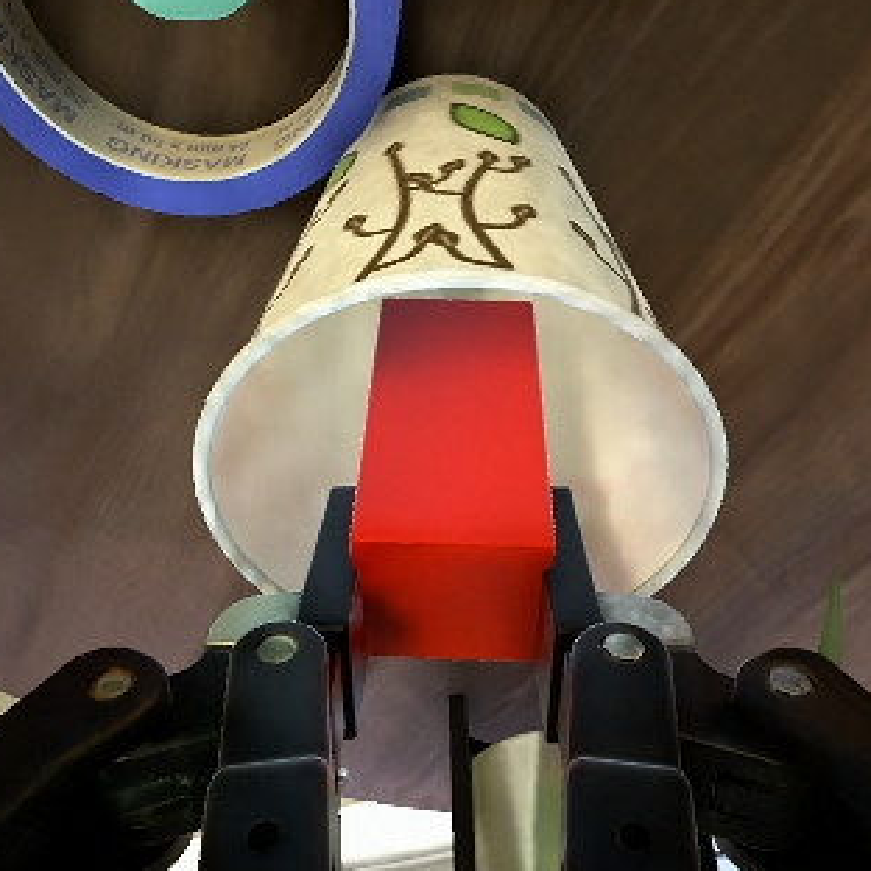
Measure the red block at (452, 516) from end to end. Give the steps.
Real size ≈ 6.4 cm
Opposite edges: (449, 658), (458, 299)
Size in the image = √((458 - 449)² + (658 - 299)²) = 359 px
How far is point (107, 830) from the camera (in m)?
0.107
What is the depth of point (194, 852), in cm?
93.9
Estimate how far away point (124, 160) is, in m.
0.206
